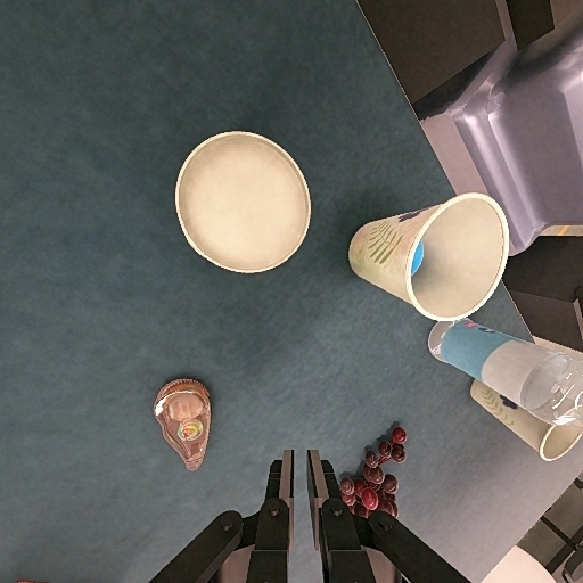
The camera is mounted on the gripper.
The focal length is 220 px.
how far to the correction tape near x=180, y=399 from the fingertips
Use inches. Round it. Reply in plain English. From the end effector fingertips to the correction tape near x=180, y=399 it is 4 in.
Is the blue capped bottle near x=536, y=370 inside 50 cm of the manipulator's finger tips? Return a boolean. True
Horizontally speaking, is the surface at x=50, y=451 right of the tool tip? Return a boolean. False
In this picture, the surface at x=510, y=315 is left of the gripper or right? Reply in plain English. In the photo, the surface at x=510, y=315 is found to the right of the gripper.
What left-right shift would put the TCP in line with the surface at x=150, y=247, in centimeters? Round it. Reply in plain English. The left-right offset of the surface at x=150, y=247 with respect to the end effector is 10 cm to the left.
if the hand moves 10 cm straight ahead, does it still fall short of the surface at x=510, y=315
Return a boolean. True
